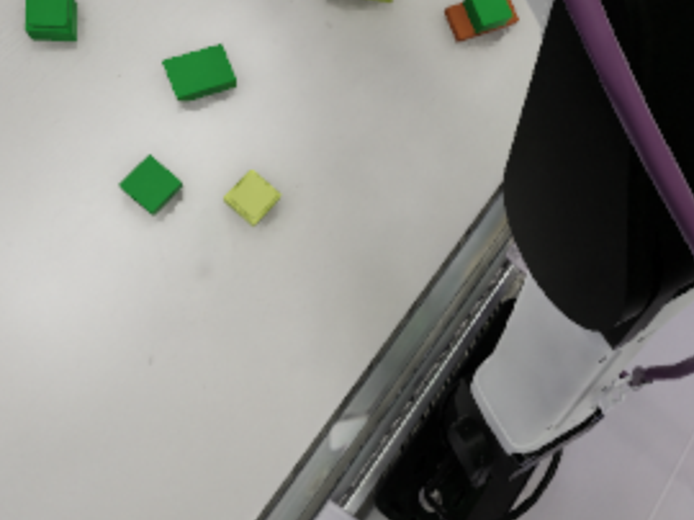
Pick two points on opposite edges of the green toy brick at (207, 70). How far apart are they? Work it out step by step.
Actual size ~ 4.8 cm
Edges: (169, 82), (231, 64)
Size in the image = sqrt((231 - 169)**2 + (82 - 64)**2) = 65 px
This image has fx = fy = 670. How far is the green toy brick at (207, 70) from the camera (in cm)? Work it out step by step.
Depth = focal length * actual size / size in the image = 670 * 4.8 / 65 = 49.5 cm
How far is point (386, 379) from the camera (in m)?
0.56
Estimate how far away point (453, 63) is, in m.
0.61
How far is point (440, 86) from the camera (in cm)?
60.2
